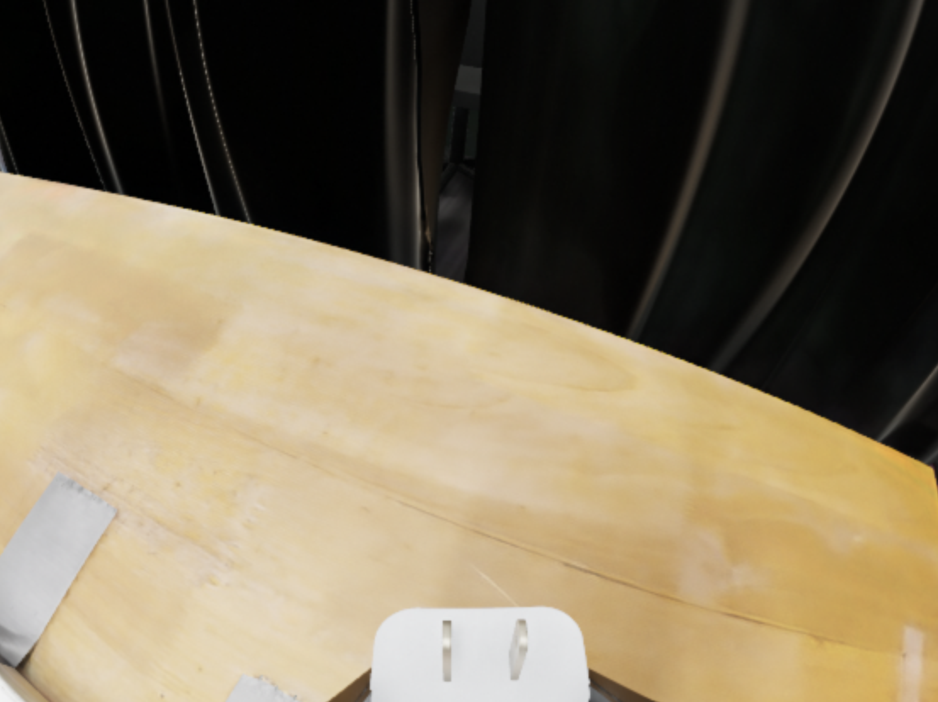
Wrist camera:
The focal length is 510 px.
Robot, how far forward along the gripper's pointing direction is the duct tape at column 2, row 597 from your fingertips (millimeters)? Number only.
37

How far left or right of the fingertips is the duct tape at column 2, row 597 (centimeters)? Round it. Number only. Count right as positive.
-21

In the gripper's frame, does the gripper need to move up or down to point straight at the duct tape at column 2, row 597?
down

